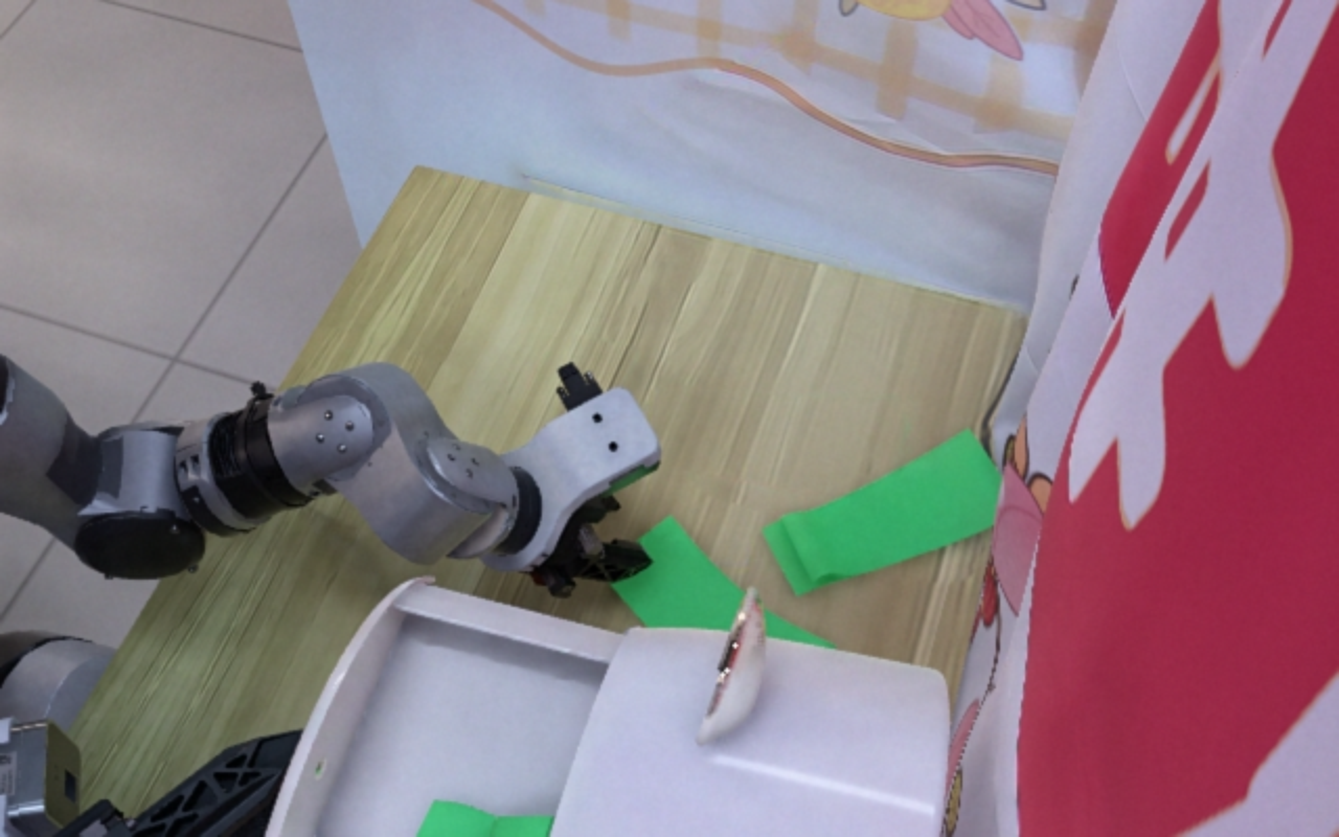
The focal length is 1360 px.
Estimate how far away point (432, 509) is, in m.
0.661
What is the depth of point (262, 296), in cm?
190.8
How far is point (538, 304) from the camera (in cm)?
96.0
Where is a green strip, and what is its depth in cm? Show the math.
Pixel: (952, 490)
Opposite edges: (782, 570), (997, 469)
Apparent size = sqrt((997 - 782)^2 + (570 - 469)^2) = 238 px
Actual size: about 15.9 cm
Depth = focal length * actual size / apparent size = 1360 * 15.9 / 238 = 90.9 cm
